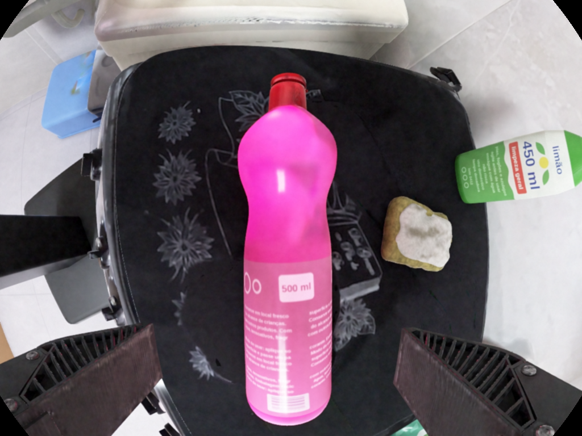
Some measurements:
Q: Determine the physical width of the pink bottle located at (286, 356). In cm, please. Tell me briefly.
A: Approximately 5.5 centimetres.
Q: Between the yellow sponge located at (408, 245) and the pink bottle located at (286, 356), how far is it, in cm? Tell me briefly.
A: It's about 14.7 centimetres.
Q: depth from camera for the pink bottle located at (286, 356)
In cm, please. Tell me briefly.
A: Close to 12.8 centimetres.
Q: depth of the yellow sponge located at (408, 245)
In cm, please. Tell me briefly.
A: I'd estimate 20.1 centimetres.
